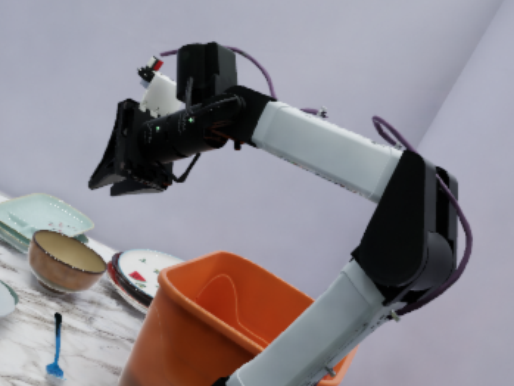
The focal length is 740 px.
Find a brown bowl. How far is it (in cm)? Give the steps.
Location: (64, 255)
Endpoints: (28, 247), (96, 281)
Apparent span = sqrt((96 - 28)^2 + (281 - 247)^2) = 76 px
Real span: about 12.0 cm
Depth = focal length * real span / apparent span = 740 * 12.0 / 76 = 116.8 cm
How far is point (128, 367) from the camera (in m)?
0.992
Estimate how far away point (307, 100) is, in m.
1.510
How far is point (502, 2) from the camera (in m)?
1.485
